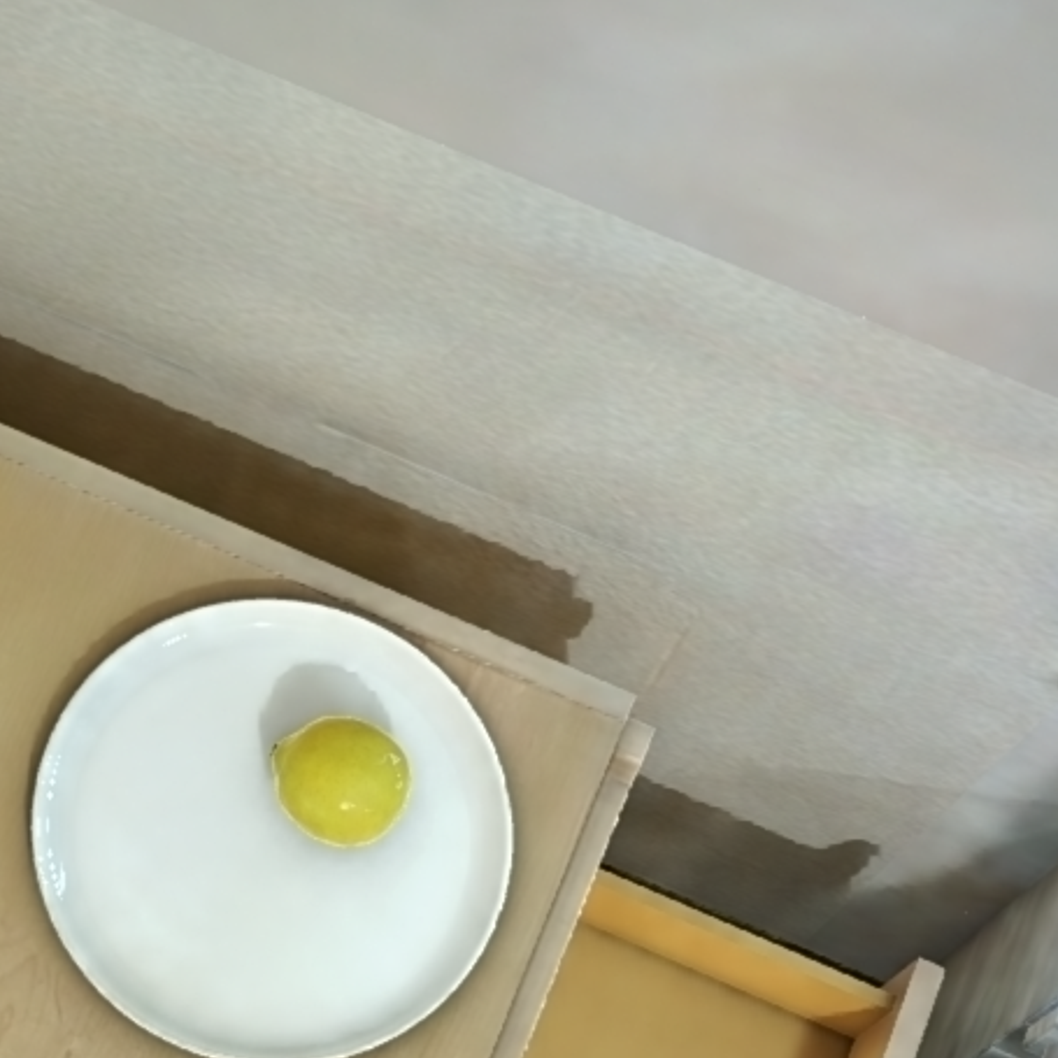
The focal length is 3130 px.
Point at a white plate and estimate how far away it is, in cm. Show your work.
Location: (236, 926)
Opposite edges: (33, 833), (511, 833)
Span in the image = 511 - 33 = 478 px
Physical span ≈ 26.5 cm
Distance from the camera = focal length · physical span / span in the image = 3130 · 26.5 / 478 = 173.5 cm
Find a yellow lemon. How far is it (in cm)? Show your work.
Location: (361, 780)
Opposite edges: (314, 721), (374, 841)
Span in the image = √((374 - 314)² + (841 - 721)²) = 134 px
Physical span ≈ 7.3 cm
Distance from the camera = focal length · physical span / span in the image = 3130 · 7.3 / 134 = 170.5 cm
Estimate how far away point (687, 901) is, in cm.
239.1
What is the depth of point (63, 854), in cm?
172.1
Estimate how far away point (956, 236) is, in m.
1.41
